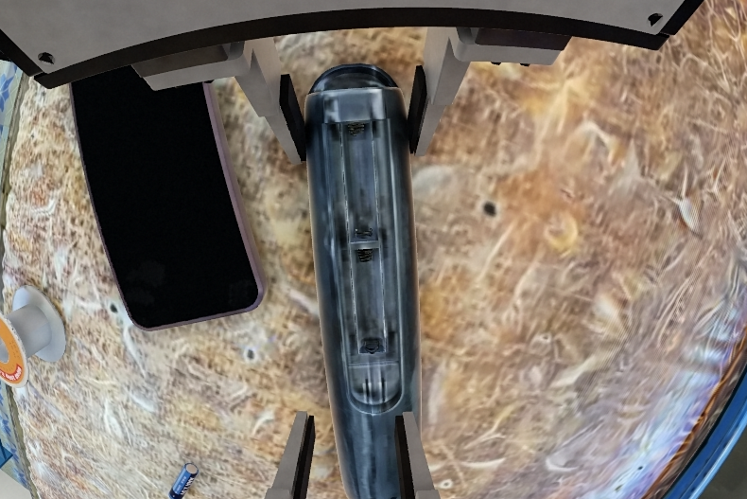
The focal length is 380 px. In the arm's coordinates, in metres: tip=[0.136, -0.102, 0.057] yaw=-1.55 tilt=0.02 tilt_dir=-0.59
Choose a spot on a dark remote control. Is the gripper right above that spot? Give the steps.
Dark remote control: pixel (375, 199)
Spot straight below the gripper: (355, 395)
Gap right in the picture ≈ 0.010 m
Gap up in the picture ≈ 0.089 m
Picture right, in the arm's axes = (cos(yaw), sin(yaw)) = (cos(-1.55), sin(-1.55)) = (0.021, -1.000)
Picture up, in the arm's axes = (-sin(yaw), cos(yaw)) = (1.000, 0.021)
Move = gap right × picture right + gap up × picture up = 0.010 × (0.021, -1.000) + 0.089 × (1.000, 0.021) = (0.089, -0.008) m
Goal = tip + move = (0.136, -0.102) + (0.089, -0.008) = (0.225, -0.110) m
Distance to move = √(0.089² + (-0.008)²) = 0.089 m
Lined up (within 0.02 m)? 0.089 ≥ 0.02, so no
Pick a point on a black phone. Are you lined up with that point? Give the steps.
Black phone: pixel (171, 161)
Spot straight below the gripper: (355, 395)
Gap right in the picture ≈ -0.080 m
Gap up in the picture ≈ 0.107 m
Picture right, in the arm's axes = (cos(yaw), sin(yaw)) = (cos(-1.55), sin(-1.55)) = (0.021, -1.000)
Picture up, in the arm's axes = (-sin(yaw), cos(yaw)) = (1.000, 0.021)
Move = gap right × picture right + gap up × picture up = -0.080 × (0.021, -1.000) + 0.107 × (1.000, 0.021) = (0.105, 0.082) m
Goal = tip + move = (0.136, -0.102) + (0.105, 0.082) = (0.241, -0.020) m
Distance to move = √(0.105² + 0.082²) = 0.133 m
Lined up (within 0.02 m)? 0.133 ≥ 0.02, so no
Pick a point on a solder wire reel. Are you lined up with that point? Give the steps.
Solder wire reel: pixel (37, 322)
Spot straight below the gripper: (355, 395)
Gap right in the picture ≈ -0.194 m
Gap up in the picture ≈ 0.018 m
Picture right, in the arm's axes = (cos(yaw), sin(yaw)) = (cos(-1.55), sin(-1.55)) = (0.021, -1.000)
Picture up, in the arm's axes = (-sin(yaw), cos(yaw)) = (1.000, 0.021)
Move = gap right × picture right + gap up × picture up = -0.194 × (0.021, -1.000) + 0.018 × (1.000, 0.021) = (0.014, 0.194) m
Goal = tip + move = (0.136, -0.102) + (0.014, 0.194) = (0.150, 0.092) m
Distance to move = √(0.014² + 0.194²) = 0.195 m
Lined up (within 0.02 m)? 0.195 ≥ 0.02, so no
